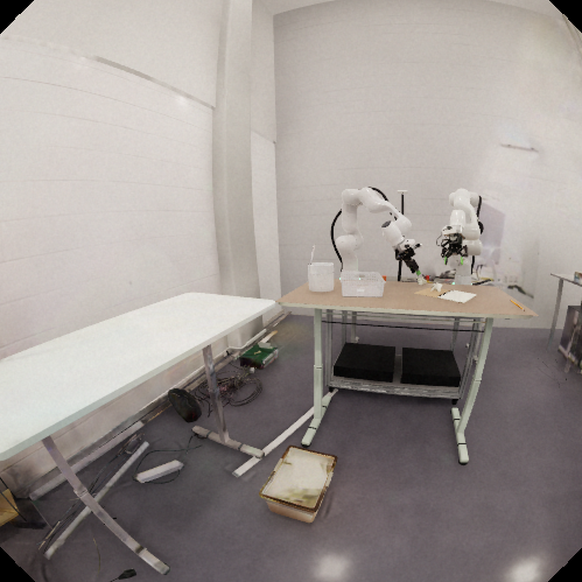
Question: Tell me the depth offset from the spot at (x=113, y=359) to the box at (x=296, y=492).
Answer: 0.29 metres

Question: Tell me the depth offset from the white trash bin at (x=324, y=277) to the green case at (x=260, y=362).
Answer: 1.01 metres

Question: Tell me the depth offset from the spot at (x=20, y=355) to the white plastic basket at (x=349, y=292).
Answer: 0.64 metres

